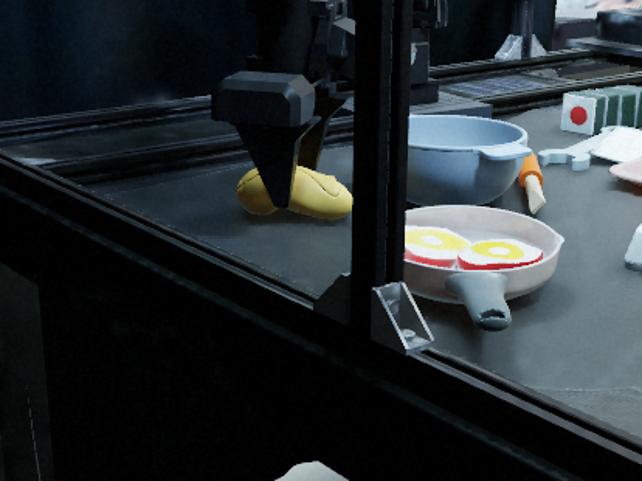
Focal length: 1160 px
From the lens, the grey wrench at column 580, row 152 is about 40.3 inches away.
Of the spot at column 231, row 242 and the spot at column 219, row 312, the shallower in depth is the spot at column 219, row 312.
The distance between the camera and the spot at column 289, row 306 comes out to 25.5 inches.
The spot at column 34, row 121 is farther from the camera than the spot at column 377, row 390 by 20.4 inches.
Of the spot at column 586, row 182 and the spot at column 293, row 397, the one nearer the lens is the spot at column 293, row 397.
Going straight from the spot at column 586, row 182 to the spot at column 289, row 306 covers 16.1 inches.
